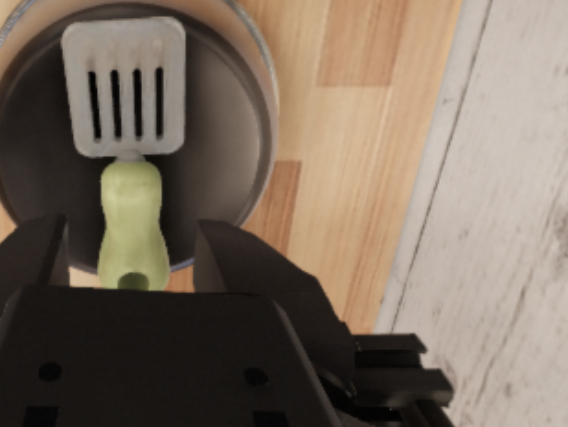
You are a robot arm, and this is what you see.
Checking: how far is the point at (324, 315) from my camera right now? Round it.
=> 3 inches
Range to the point at (381, 115)? Round it.
=> 8 inches
The point at (324, 315) is how far from the point at (381, 115)? Round it.
=> 6 inches
Need depth of the point at (15, 57) from the camera. Round it.
=> 5 inches
If I'm looking through this camera, how far away is the point at (399, 142)? Round it.
=> 9 inches
Is it more than 7 inches from the camera to the point at (52, 118)? (yes/no)
=> no
